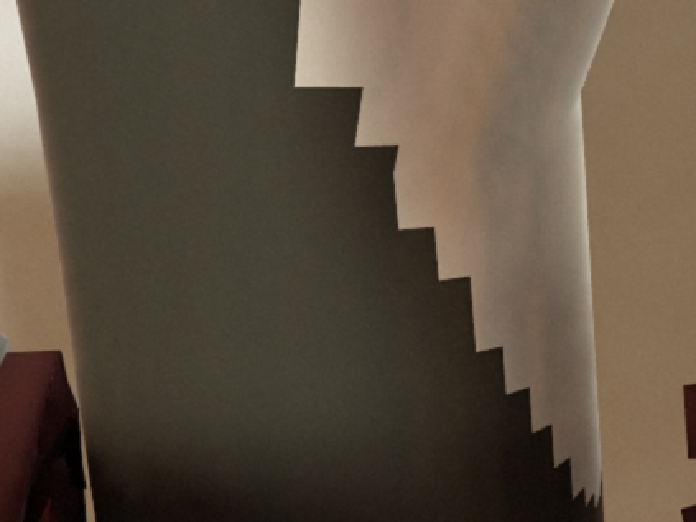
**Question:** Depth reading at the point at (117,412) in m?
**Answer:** 0.064m.

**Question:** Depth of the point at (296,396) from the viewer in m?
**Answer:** 0.061m.

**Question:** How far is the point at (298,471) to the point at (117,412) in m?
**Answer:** 0.007m.

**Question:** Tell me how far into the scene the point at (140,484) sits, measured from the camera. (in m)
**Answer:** 0.065m.

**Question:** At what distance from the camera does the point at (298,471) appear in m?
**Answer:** 0.063m.

